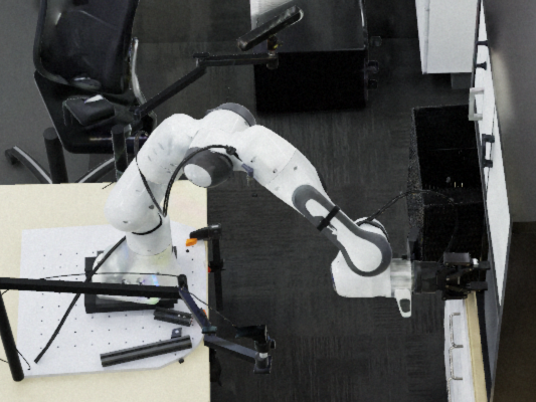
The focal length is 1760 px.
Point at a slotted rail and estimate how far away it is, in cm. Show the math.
Position in the image: (145, 352)
Edges: (100, 360), (191, 341)
Size in the image = √((191 − 100)² + (360 − 341)²) = 93 px
Actual size ≈ 22.5 cm
Distance from the camera = focal length × actual size ÷ size in the image = 1760 × 22.5 ÷ 93 = 425.8 cm
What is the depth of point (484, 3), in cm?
389.9
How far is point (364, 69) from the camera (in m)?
5.71
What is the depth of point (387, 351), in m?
5.29
